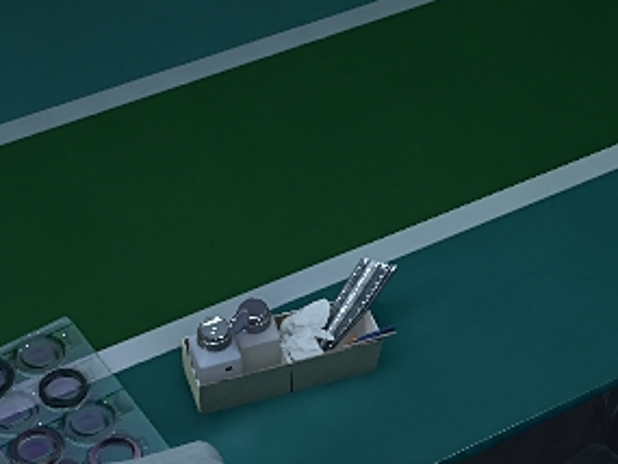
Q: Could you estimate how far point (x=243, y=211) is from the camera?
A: 6.9 ft.
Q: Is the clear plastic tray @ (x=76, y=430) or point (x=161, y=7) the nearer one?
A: The clear plastic tray @ (x=76, y=430).
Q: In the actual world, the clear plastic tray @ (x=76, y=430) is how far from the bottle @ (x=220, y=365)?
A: 0.6 ft.
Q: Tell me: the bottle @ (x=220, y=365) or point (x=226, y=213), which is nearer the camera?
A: The bottle @ (x=220, y=365).
